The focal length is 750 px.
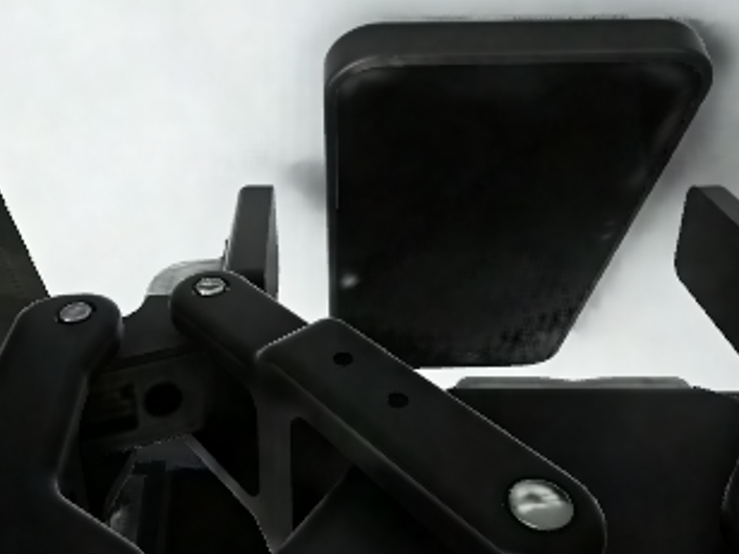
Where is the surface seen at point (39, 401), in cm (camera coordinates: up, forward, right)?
(-1.4, 9.1, -3.9)

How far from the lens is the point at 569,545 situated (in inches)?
2.80

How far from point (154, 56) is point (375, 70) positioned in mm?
40

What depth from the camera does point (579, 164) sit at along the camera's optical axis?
0.147 metres

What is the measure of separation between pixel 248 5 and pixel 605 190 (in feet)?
0.271

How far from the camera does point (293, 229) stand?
0.181 m

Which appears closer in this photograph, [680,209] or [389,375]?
[389,375]

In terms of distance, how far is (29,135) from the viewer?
0.145 m

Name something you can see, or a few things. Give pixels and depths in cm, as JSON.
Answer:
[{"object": "black rectangular slab", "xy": [555, 159], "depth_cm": 14.5}]

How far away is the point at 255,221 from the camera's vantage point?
0.137m

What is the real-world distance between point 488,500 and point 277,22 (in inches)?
3.27

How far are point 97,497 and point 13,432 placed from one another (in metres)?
0.026

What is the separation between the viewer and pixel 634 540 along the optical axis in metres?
0.080

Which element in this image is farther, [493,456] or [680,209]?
[680,209]

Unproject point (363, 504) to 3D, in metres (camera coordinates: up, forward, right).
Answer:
(-0.022, 0.083, -0.001)

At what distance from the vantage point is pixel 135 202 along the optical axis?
0.168 meters

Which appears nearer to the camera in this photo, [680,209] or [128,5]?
[128,5]

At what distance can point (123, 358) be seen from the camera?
0.353 feet
